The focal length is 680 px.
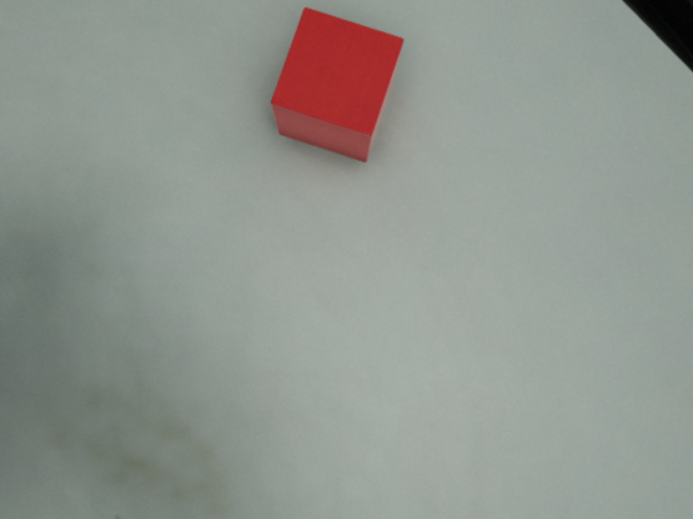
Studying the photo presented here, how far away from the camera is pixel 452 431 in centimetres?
27.7

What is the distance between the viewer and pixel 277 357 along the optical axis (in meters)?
0.279

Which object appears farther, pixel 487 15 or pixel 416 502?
pixel 487 15

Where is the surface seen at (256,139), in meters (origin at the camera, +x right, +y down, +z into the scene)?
(-0.038, -0.051, 0.290)

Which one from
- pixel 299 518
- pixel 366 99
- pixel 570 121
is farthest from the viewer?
pixel 570 121

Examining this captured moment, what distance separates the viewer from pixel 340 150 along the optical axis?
0.283m

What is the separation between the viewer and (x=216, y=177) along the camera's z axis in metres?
0.287

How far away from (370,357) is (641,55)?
0.572 feet

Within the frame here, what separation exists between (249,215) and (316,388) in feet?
0.254

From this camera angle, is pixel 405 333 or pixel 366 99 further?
pixel 405 333

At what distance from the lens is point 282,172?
288 millimetres

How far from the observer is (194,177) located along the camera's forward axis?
0.941ft

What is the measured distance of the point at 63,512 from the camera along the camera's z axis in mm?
270

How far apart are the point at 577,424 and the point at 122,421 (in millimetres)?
185

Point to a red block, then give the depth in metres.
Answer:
(317, 90), 0.252 metres

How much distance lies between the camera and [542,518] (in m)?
0.274

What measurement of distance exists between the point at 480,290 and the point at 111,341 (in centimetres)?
15.3

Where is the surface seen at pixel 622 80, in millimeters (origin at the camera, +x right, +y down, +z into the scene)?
(118, -77, 296)
